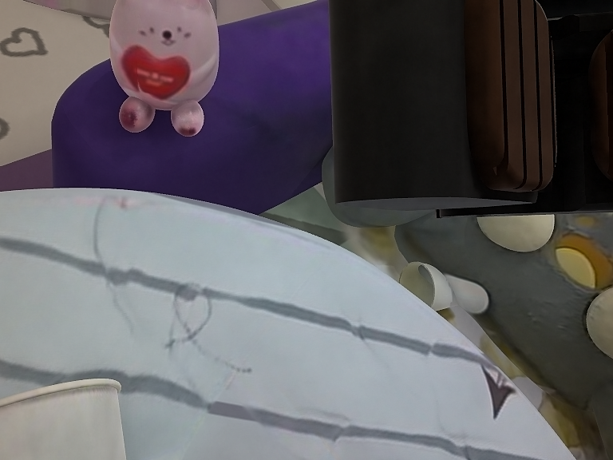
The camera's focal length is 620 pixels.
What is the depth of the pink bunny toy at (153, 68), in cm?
57.9
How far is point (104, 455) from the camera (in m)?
0.23
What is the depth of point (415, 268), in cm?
88.0
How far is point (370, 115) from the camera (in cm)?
4.7
